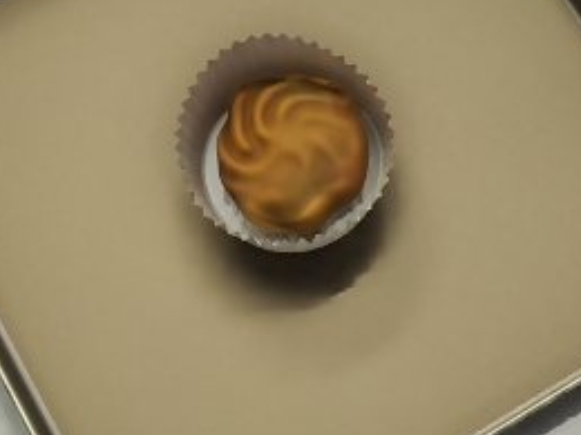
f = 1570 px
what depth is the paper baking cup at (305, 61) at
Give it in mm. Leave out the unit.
425

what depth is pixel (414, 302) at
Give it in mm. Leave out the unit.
417

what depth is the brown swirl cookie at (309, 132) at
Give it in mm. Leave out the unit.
417

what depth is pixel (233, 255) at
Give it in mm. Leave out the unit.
427

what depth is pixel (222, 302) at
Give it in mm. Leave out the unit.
424

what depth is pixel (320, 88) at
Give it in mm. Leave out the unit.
425

